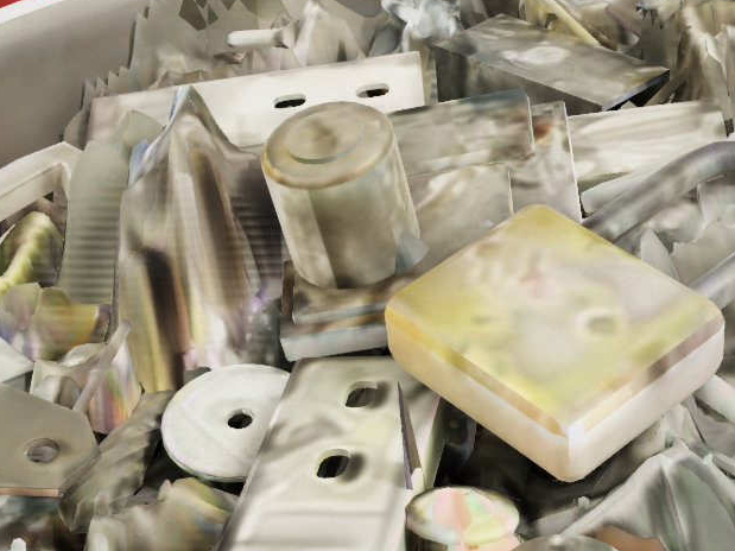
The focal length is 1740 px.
[INFO] distance from camera to the point at (320, 57): 28.7 cm
[INFO] the small brass coloured padlock seen at (536, 334) z distance from camera: 19.8 cm
[INFO] straight-line distance the small brass coloured padlock seen at (536, 334) to the point at (52, 513): 6.9 cm
[INFO] the point at (52, 513) distance to camera: 22.3 cm
